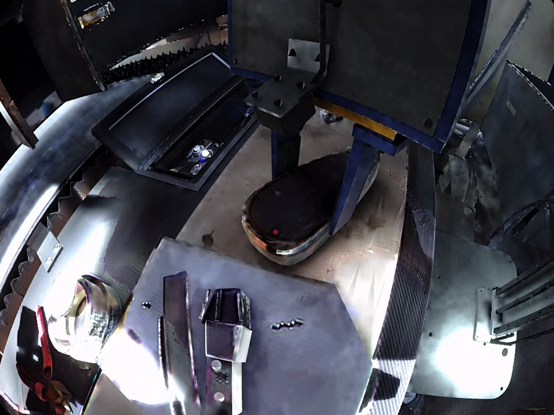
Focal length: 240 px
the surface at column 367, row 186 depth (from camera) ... 20.1 centimeters
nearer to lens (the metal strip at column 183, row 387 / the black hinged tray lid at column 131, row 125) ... the metal strip
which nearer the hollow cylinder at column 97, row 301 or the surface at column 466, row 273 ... the hollow cylinder at column 97, row 301
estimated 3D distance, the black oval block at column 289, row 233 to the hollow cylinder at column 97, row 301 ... 19.3 centimeters
